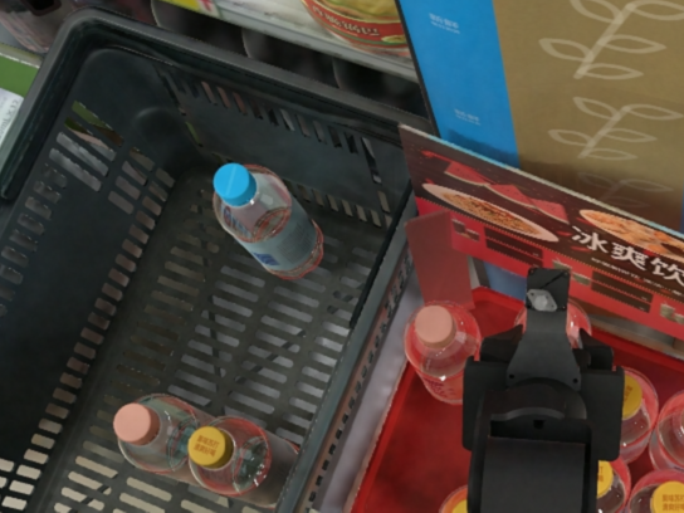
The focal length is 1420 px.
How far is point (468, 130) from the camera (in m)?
0.856
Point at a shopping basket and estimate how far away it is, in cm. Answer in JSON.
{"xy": [79, 255], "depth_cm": 119.6}
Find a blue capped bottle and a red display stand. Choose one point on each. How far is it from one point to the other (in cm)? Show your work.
Blue capped bottle: at (277, 226), depth ≈ 113.9 cm
Red display stand: at (672, 283), depth ≈ 90.9 cm
Difference in the image plane ≈ 28.7 cm
Depth difference = 113.9 - 90.9 = 23.0 cm
Total distance = √(difference in the image plane² + depth difference²) = √(28.7² + 23.0²) = 36.8 cm
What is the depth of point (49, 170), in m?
1.202
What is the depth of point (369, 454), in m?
1.252
